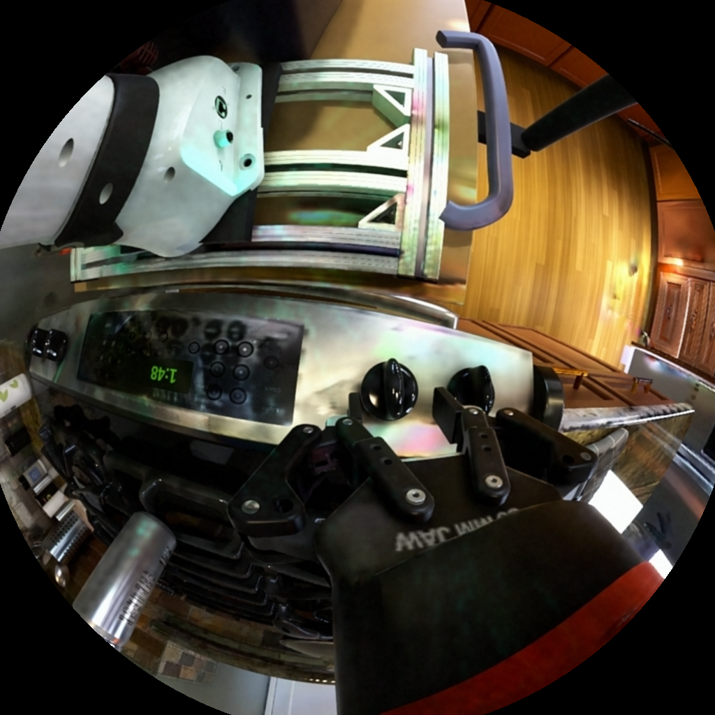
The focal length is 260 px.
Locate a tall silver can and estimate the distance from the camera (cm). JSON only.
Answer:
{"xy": [158, 543], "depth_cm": 15.2}

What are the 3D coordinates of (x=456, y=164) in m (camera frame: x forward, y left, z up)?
(0.210, -0.105, 0.205)

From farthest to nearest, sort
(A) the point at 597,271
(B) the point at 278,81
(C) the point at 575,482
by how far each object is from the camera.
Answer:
(A) the point at 597,271, (B) the point at 278,81, (C) the point at 575,482

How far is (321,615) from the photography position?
255mm

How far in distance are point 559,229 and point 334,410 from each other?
1413 mm

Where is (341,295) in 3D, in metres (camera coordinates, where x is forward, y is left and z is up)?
(0.346, 0.021, 0.084)

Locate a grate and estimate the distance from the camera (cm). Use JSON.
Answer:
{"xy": [264, 610], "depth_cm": 26.2}

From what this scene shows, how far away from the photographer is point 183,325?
21.2 cm

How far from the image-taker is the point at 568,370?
12.37 inches

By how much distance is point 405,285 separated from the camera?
0.840ft

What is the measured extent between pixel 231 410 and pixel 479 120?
39.9cm

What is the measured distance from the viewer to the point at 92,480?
8.71 inches

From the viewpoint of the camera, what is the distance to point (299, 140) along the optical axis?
0.669ft

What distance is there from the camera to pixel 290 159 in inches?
7.18

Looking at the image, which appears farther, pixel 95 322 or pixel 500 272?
pixel 500 272

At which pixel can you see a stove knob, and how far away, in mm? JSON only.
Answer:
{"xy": [395, 387], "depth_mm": 176}

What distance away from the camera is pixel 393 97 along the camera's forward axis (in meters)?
0.167

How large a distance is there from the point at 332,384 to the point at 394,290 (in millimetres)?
118

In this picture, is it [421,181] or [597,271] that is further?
[597,271]

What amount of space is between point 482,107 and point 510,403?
1.412 metres
